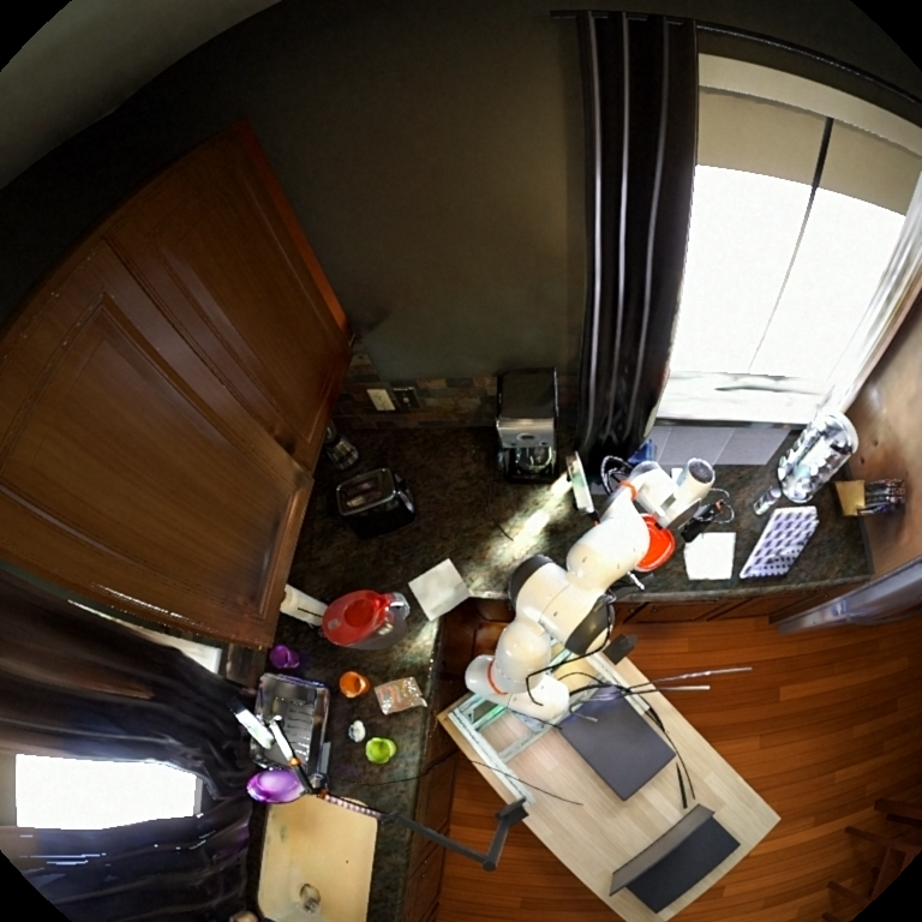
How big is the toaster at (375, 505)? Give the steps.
True size ≈ 23.0 cm
Opposite edges: (365, 473), (385, 534)
Size in pixels = √((385 − 365)² + (534 − 473)²) = 64 px
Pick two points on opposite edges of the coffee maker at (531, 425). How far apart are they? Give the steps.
True size ≈ 17.2 cm
Opposite edges: (497, 427), (556, 425)
Size in pixels = √((556 − 497)² + (427 − 425)²) = 59 px
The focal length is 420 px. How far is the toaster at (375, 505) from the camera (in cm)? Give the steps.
Distance = focal length × true size / size in pixels = 420 × 23.0 / 64 = 150.9 cm
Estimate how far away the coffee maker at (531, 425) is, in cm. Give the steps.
Distance = focal length × true size / size in pixels = 420 × 17.2 / 59 = 122.4 cm
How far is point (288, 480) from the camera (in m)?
0.894
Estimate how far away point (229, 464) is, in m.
0.711
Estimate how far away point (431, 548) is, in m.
1.401
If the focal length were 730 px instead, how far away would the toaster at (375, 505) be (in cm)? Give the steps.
Distance = focal length × true size / size in pixels = 730 × 23.0 / 64 = 262.3 cm
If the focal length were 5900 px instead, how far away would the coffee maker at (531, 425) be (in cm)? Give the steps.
Distance = focal length × true size / size in pixels = 5900 × 17.2 / 59 = 1720.0 cm
